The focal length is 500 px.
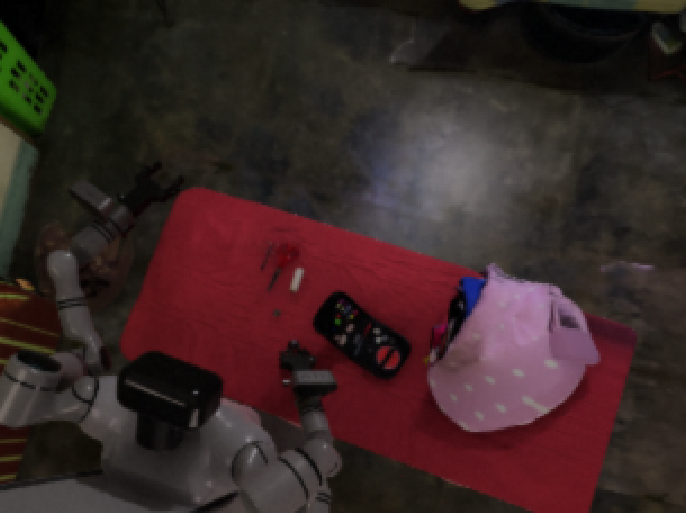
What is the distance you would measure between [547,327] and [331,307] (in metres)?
0.493

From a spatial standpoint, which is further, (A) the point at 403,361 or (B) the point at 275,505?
(A) the point at 403,361

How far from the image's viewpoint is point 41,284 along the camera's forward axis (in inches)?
83.83

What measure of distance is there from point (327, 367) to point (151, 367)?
0.580 metres

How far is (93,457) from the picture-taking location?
1896 mm

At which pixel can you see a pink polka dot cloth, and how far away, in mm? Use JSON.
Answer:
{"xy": [509, 370], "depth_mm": 1129}

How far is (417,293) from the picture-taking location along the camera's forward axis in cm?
129.4

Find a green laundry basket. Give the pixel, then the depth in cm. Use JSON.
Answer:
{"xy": [5, 75], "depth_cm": 210.8}

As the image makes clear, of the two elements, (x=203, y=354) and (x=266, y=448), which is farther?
(x=203, y=354)

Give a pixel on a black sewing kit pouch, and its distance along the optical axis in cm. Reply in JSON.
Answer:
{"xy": [345, 316], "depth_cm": 122.3}

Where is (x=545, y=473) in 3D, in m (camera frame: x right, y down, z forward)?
(0.472, 0.514, 1.128)

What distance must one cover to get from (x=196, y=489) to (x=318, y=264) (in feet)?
2.256

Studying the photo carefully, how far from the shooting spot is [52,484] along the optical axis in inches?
26.48

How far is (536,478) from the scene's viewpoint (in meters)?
1.126

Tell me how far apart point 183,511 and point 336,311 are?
1.933ft

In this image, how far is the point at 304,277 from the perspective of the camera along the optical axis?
1.327 meters

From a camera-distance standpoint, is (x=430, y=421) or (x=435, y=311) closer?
(x=430, y=421)

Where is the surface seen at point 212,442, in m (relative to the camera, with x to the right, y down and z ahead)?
(-0.219, 0.312, 0.793)

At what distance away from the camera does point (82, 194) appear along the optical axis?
1052 mm

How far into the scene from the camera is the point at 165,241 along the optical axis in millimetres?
1393
